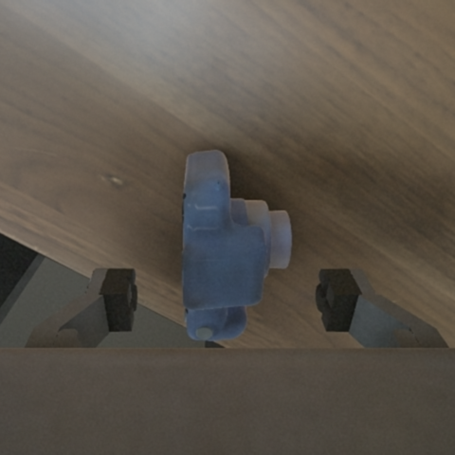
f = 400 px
| the point at <306, 46> horizontal side vs hand | right |
| Euclidean distance to the point at <255, 315> from fingertips | 93 millimeters |
| jaw alignment to the point at <36, 6> | 77 millimeters to the left, then 91 millimeters up |
